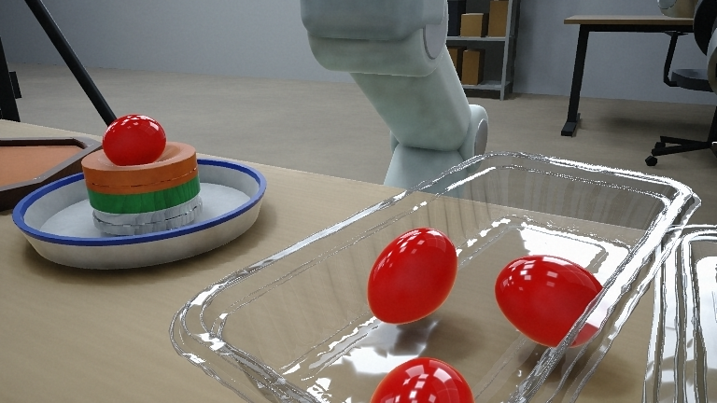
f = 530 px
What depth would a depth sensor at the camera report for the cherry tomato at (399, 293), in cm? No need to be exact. 18
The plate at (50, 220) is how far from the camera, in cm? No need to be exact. 28
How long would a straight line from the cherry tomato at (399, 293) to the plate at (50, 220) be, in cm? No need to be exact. 21
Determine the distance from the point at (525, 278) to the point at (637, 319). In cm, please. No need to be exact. 6
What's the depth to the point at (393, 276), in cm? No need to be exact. 18
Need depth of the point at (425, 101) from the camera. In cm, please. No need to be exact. 95
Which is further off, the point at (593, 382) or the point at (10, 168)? point at (10, 168)
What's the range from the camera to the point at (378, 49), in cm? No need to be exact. 80
